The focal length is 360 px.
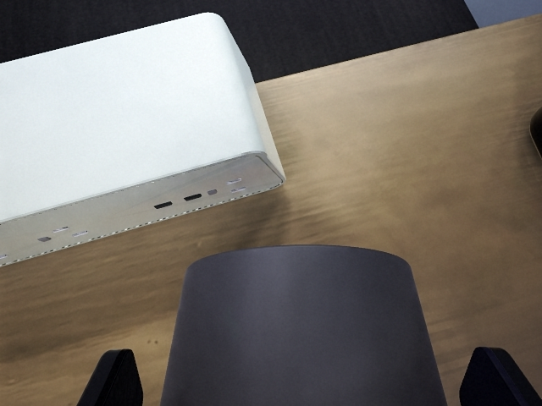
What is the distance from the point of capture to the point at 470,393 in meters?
0.09

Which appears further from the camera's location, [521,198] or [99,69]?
[521,198]

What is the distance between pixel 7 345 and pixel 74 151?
10.9 centimetres

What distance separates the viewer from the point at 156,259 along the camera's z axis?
18.9cm

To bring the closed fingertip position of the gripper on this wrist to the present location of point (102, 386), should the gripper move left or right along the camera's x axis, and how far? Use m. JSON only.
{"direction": "left", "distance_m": 0.044}

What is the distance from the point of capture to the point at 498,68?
0.722 ft

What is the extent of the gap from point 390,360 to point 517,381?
0.089 feet

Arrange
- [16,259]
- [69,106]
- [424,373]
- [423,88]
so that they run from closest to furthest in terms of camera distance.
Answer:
1. [424,373]
2. [69,106]
3. [16,259]
4. [423,88]

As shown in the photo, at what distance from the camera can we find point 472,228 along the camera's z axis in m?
0.19

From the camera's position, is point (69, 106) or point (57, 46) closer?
point (69, 106)

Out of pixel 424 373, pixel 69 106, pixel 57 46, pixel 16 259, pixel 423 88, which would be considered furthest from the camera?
pixel 57 46

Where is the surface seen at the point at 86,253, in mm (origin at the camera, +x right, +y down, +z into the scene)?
(-98, 27, 191)

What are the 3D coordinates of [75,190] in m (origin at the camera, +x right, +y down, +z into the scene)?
(-0.077, -0.005, 0.141)

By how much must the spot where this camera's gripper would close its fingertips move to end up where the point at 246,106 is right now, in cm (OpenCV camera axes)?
(-1.8, -7.9, 5.0)

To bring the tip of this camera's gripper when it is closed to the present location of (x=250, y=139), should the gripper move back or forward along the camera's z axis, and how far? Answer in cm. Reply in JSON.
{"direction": "forward", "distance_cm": 4.3}

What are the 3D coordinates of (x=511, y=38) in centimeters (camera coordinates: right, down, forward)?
(15.1, -10.4, 22.6)

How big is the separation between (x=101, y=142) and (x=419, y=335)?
13.7 cm

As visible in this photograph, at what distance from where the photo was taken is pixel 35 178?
0.14 metres

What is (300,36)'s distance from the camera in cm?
112.5

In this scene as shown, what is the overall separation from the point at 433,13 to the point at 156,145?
1278 mm

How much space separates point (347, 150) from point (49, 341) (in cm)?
18.5

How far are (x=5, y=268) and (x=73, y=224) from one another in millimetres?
62

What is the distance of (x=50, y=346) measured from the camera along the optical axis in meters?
0.18

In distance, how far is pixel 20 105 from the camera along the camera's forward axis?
0.15 metres

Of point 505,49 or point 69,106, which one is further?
point 505,49

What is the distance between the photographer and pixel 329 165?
8.00 inches

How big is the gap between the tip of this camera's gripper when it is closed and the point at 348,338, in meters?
0.02
